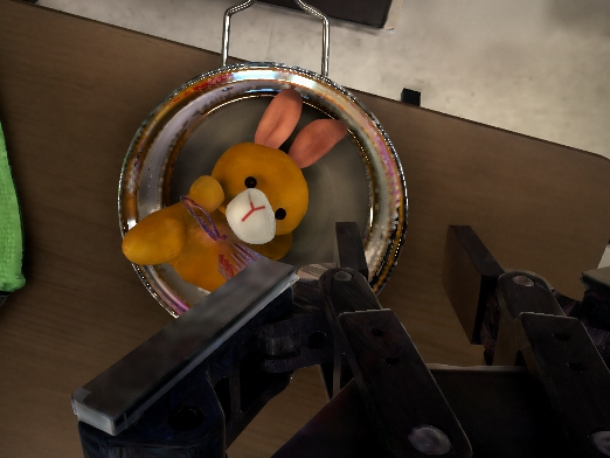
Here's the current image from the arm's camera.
The z-distance from the camera to the orange plush toy seen at (206, 256) is 0.17 metres.
The z-distance from the camera to the spot at pixel (4, 217) is 0.20 metres.
The z-distance from the camera to the spot at pixel (443, 339) is 0.21 metres.
The z-distance from the camera to the spot at pixel (115, 174) is 0.20 metres.
The z-distance from the camera to the spot at pixel (227, 228) is 0.17 metres.
